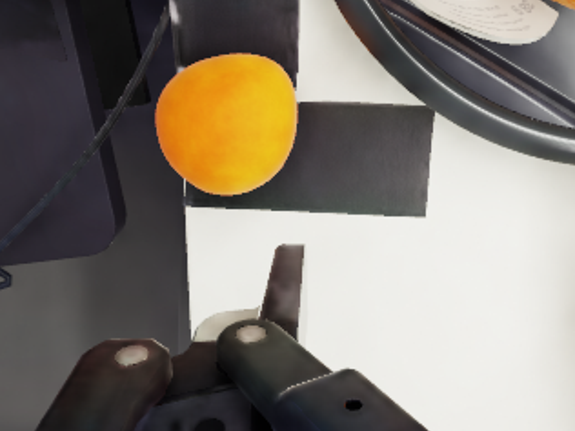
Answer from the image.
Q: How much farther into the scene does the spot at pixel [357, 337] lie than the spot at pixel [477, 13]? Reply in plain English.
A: I'd say 9.6 cm.
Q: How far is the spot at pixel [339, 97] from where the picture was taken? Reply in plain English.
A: Around 30.2 cm.
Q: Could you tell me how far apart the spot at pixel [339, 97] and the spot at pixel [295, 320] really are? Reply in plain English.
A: Around 18.7 cm.
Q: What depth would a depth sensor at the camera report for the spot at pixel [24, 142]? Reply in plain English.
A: It's about 36.8 cm away.
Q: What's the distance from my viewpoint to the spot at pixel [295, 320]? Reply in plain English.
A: 12.9 cm or so.
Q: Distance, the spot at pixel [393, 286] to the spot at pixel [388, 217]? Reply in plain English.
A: Around 3.3 cm.
